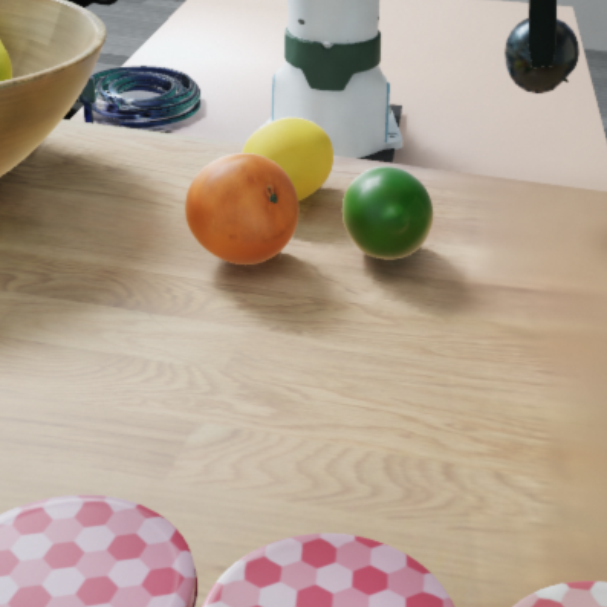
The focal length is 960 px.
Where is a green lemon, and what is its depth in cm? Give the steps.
Position in the image: (402, 222)
Opposite edges: (387, 167), (387, 259)
Size in pixels = 259 - 167 = 92 px
Physical size: about 6.5 cm
Distance from the camera = focal length * physical size / size in pixels = 960 * 6.5 / 92 = 67.8 cm
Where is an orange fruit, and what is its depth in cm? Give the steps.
Position in the image: (234, 205)
Opposite edges: (203, 168), (282, 247)
Size in pixels = sqrt((282 - 203)^2 + (247 - 168)^2) = 112 px
Physical size: about 7.6 cm
Distance from the camera = focal length * physical size / size in pixels = 960 * 7.6 / 112 = 65.1 cm
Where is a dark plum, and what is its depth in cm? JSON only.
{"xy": [551, 77], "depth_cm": 74.2}
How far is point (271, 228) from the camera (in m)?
0.654
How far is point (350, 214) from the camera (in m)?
0.683
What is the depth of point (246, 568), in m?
0.338
